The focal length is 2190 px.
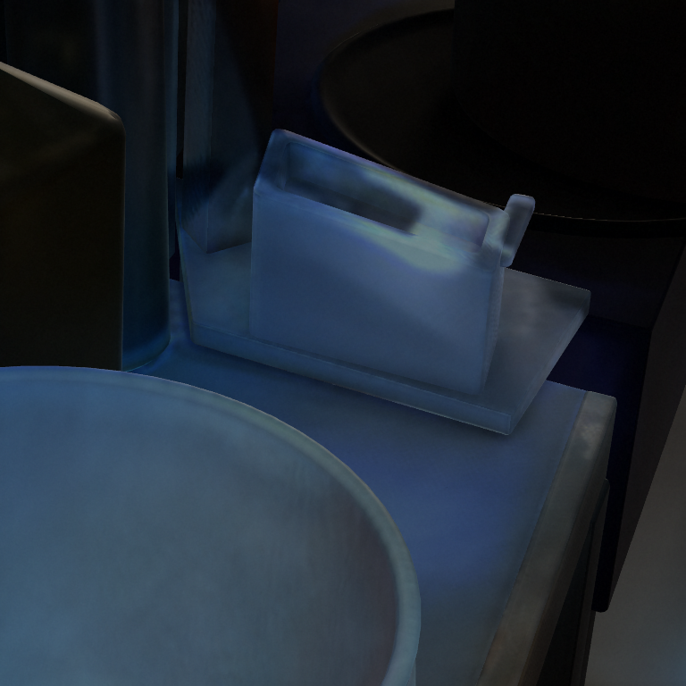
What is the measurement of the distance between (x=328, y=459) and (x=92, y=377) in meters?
0.07

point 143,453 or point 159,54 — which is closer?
point 143,453

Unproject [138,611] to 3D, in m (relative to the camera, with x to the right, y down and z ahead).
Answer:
(-0.052, 0.068, 0.558)

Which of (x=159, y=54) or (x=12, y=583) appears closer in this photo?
(x=12, y=583)

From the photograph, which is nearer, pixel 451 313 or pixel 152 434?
pixel 152 434

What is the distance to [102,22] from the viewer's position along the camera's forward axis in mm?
757

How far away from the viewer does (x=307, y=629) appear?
52.4cm

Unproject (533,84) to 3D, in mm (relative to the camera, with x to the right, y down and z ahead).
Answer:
(84, -114, 962)

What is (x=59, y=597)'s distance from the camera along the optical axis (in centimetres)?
56.0

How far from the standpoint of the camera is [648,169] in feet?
3.12

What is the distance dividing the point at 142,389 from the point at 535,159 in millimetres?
471

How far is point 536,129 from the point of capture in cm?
97.1

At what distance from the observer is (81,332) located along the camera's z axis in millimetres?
683

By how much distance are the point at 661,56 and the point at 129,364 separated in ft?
0.88

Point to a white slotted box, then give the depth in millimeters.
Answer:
(430, 292), 797 millimeters

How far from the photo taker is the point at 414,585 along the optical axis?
477mm

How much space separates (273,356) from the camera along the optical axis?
2.743ft
